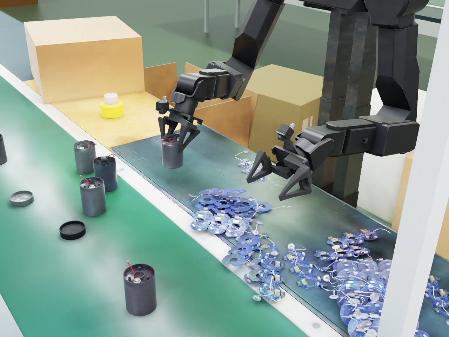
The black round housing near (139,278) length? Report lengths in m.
Around 0.10 meters long.
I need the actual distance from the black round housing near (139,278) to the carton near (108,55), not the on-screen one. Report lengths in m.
Around 1.23 meters.
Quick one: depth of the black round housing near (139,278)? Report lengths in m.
The camera is 0.97 meters from the black round housing near (139,278).
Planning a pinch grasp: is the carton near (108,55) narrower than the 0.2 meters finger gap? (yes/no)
No
